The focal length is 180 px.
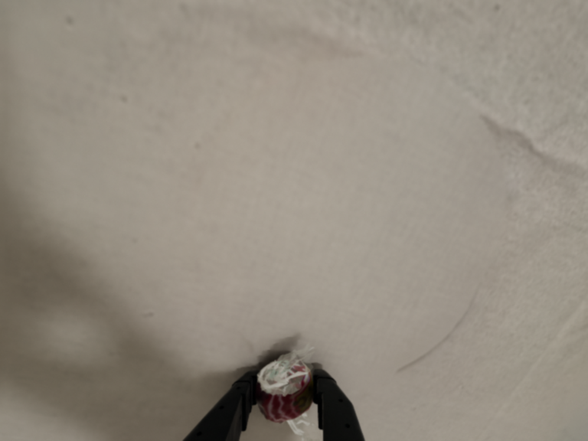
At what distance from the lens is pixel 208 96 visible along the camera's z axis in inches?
2.62

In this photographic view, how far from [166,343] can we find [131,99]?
104 mm

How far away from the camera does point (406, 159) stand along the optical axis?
79 mm

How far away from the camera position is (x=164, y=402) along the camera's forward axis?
9.5 cm

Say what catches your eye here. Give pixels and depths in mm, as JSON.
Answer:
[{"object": "wrapped candy", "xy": [276, 396], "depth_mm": 76}]

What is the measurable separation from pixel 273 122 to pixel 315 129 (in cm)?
1.6

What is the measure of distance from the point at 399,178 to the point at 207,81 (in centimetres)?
8.5

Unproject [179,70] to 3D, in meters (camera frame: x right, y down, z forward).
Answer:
(-0.040, -0.052, 0.064)

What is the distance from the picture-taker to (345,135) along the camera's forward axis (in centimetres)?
7.4

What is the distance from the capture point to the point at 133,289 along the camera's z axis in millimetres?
80

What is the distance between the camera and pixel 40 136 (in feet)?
0.211

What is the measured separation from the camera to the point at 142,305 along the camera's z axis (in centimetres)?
8.2

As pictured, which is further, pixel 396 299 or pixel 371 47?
pixel 396 299

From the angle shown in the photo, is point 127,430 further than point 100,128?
Yes

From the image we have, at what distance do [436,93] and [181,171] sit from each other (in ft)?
0.349

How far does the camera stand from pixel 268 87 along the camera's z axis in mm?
68

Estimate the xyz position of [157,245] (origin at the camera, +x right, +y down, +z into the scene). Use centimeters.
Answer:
(-5.7, 1.0, 7.7)
